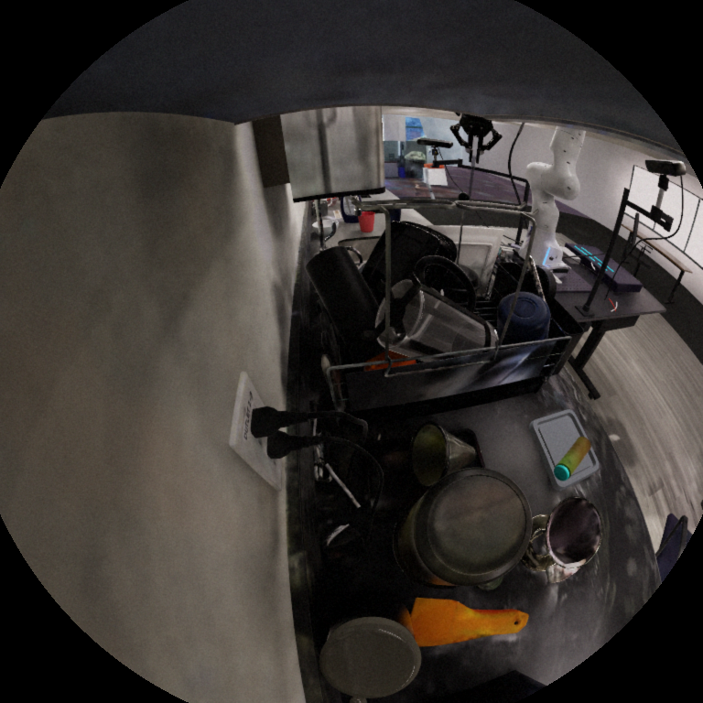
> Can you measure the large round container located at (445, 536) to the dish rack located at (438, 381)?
~24.1 cm
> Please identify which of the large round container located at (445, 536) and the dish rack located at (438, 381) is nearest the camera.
the large round container
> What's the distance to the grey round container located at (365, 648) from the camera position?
~11.0 cm
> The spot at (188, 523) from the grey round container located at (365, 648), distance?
~16.6 cm
